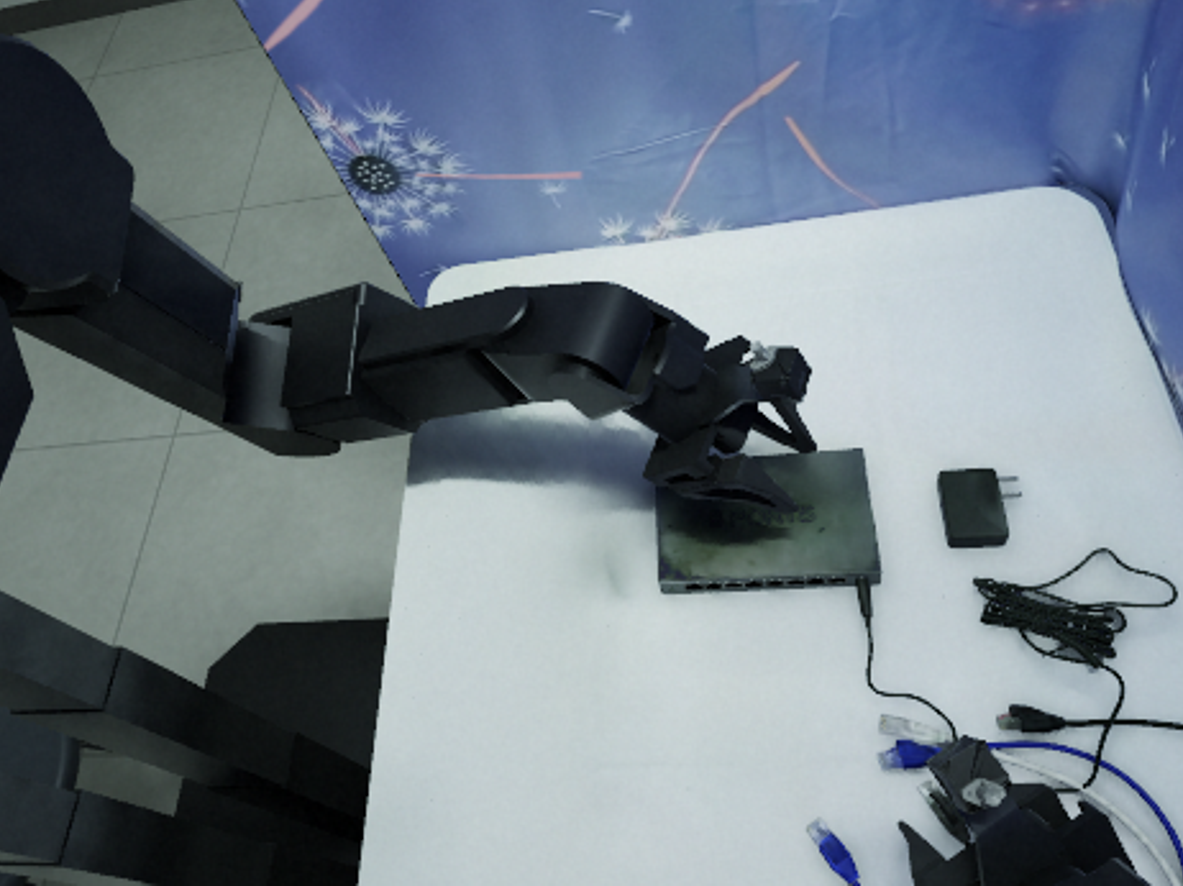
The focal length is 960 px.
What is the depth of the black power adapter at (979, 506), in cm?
70.2
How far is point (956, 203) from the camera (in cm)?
85.2
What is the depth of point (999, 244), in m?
0.82
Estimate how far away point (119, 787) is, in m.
1.54
